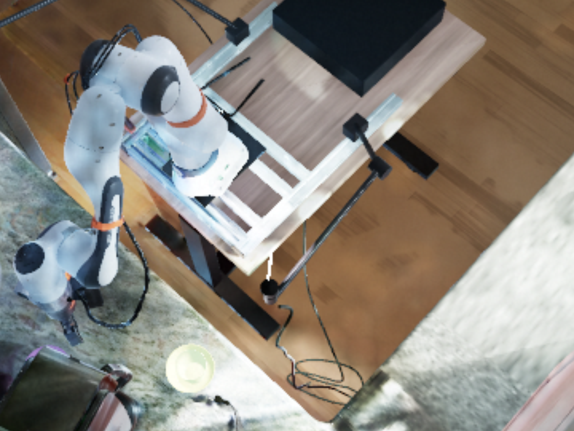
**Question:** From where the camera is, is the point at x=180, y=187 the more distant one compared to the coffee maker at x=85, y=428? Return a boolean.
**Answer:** True

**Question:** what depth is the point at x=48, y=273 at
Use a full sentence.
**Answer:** The point at x=48, y=273 is at a depth of 1.77 m.

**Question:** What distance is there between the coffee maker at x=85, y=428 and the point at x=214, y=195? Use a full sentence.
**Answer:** From the coffee maker at x=85, y=428 to the point at x=214, y=195 it is 0.85 m.

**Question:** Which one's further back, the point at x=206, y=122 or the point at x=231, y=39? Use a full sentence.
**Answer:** Between the point at x=206, y=122 and the point at x=231, y=39, the more distant from the lens is the point at x=231, y=39.

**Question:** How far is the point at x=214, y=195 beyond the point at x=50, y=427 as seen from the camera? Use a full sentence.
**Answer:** Along the depth axis, the point at x=214, y=195 lies beyond the point at x=50, y=427 by 0.68 m.

